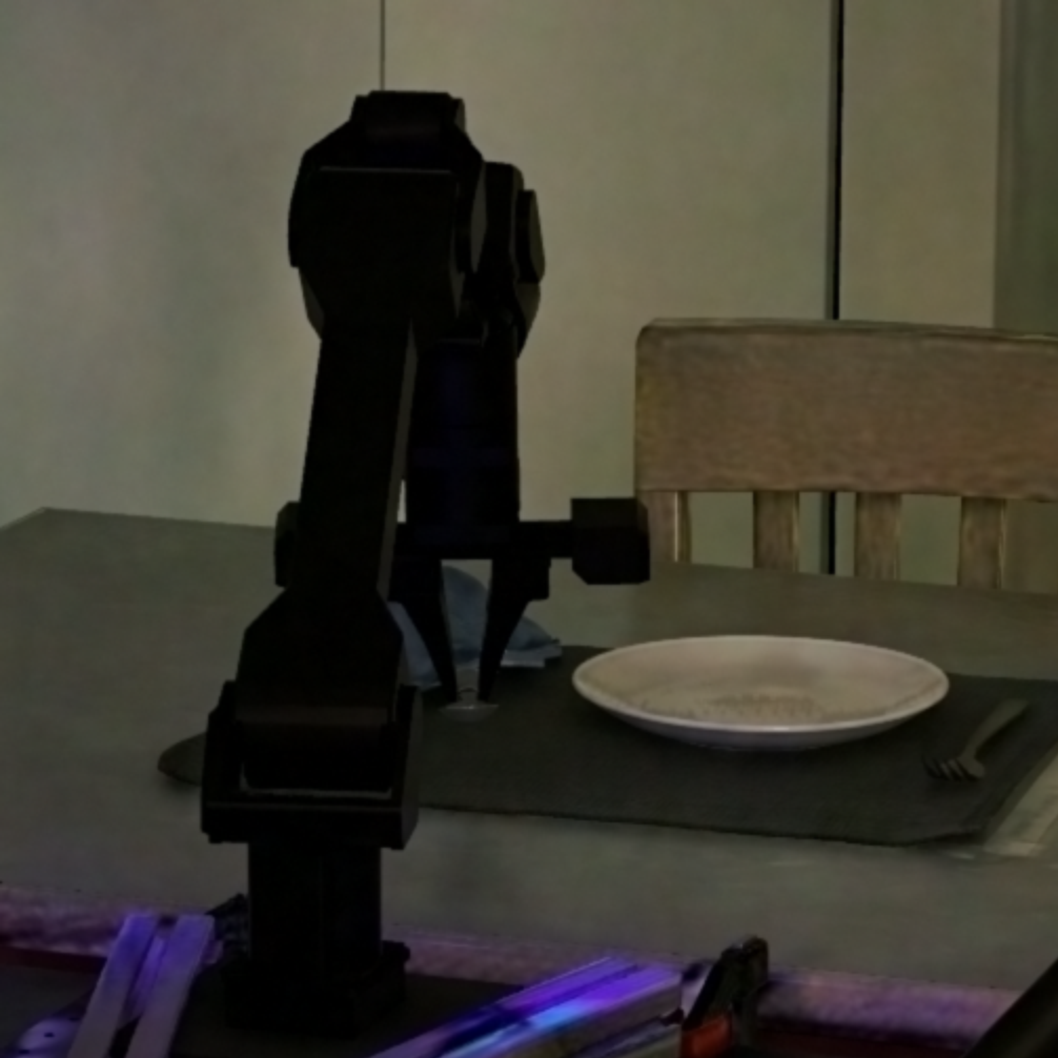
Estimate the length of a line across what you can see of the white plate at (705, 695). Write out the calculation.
Physical size ≈ 19.1 cm
Edges: (578, 693), (945, 693)
Size in the image = 945 - 578 = 367 px
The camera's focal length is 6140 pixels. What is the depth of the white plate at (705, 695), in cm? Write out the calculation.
Depth = focal length × physical size / size in the image = 6140 × 19.1 / 367 = 319.5 cm
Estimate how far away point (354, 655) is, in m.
2.612
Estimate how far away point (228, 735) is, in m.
2.605
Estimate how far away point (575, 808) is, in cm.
304.9
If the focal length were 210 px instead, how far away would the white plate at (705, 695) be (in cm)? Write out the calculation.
Depth = focal length × physical size / size in the image = 210 × 19.1 / 367 = 10.9 cm
